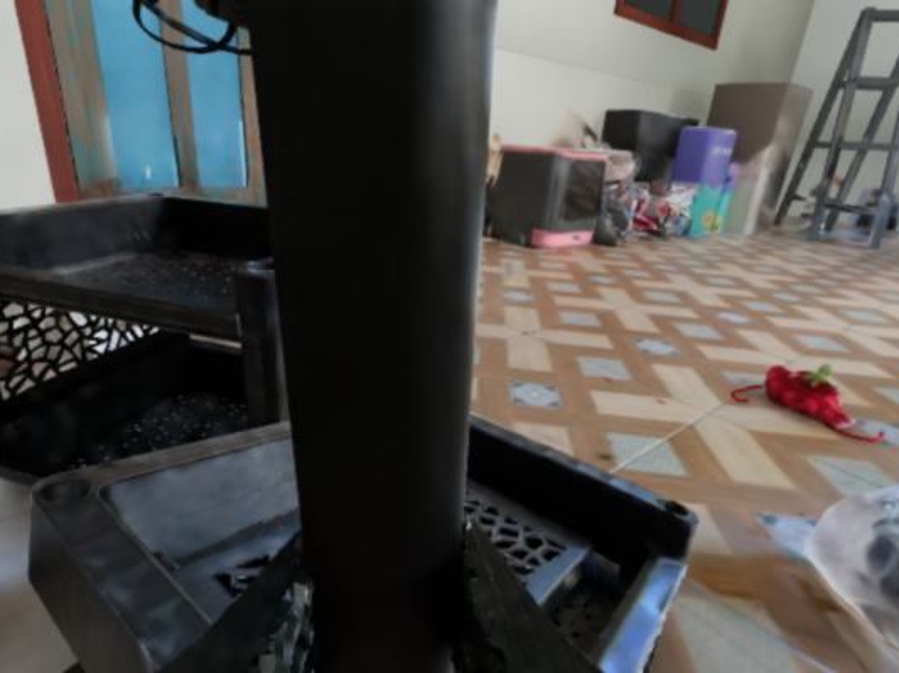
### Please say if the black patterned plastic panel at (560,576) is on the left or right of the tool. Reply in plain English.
My answer: right.

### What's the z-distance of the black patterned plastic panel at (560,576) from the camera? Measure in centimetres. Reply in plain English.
Around 36.4 cm.

